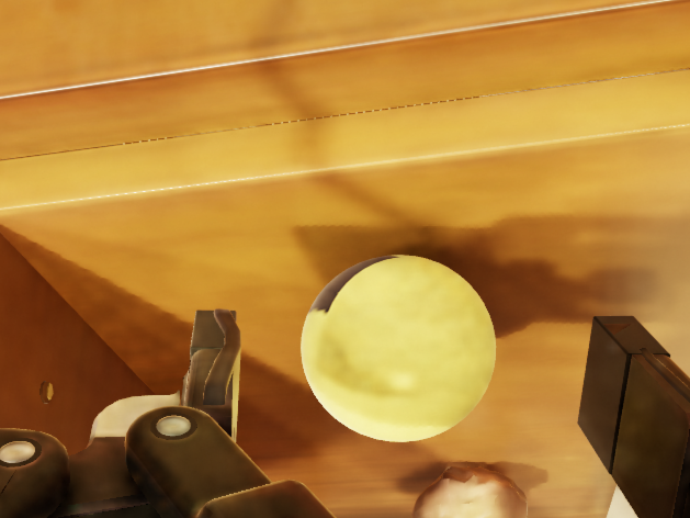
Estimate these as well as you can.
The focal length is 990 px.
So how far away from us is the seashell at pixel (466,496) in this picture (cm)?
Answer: approximately 32.2 centimetres
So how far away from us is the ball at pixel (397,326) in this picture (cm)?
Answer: approximately 17.5 centimetres
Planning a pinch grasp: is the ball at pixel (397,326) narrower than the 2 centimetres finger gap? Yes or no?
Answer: no
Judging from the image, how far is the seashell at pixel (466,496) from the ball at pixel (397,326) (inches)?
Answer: approximately 6.5 inches
